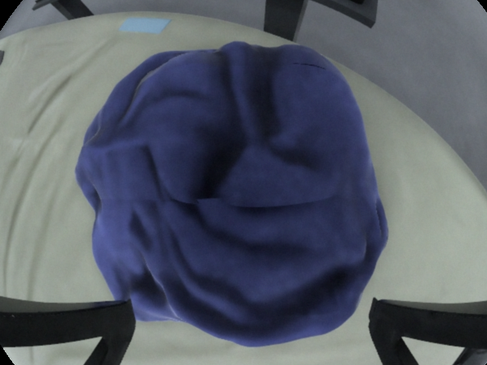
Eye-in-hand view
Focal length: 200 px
Sideways move to line up with the blue shirt at (277, 239), please. In centimetres, please. Roughly is fine. Answer: right 1
Distance from the jaw tips to the blue shirt at (277, 239) along the approach axis? In centimetres, please. Roughly is fine. Just the number. Answer: 2
Tell me the horizontal and vertical moves to align the end effector with the point at (389, 180). In centimetres, please. Roughly is fine. Answer: right 13 / up 6
Work out how much the end effector should move sideways and vertically to point at the point at (310, 361). In centimetres, please. Roughly is fine. Answer: right 6 / down 13
How far are the fingers' ends from the point at (245, 307)? In centimetres, please. Roughly is fine. Just the number. Answer: 3
